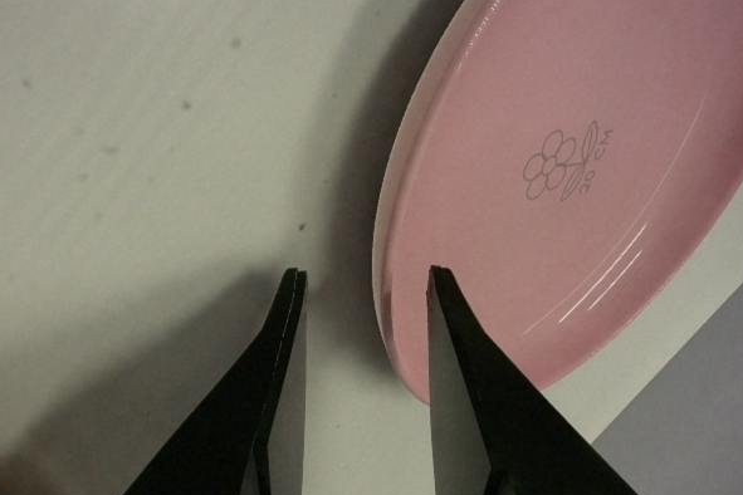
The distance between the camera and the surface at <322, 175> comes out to 14 centimetres.
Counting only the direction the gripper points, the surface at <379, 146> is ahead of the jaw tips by 3 centimetres.
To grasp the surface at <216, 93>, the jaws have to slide left.
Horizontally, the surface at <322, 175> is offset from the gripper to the left.
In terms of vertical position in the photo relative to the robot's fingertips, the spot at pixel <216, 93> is further up.
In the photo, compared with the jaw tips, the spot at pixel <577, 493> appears lower.
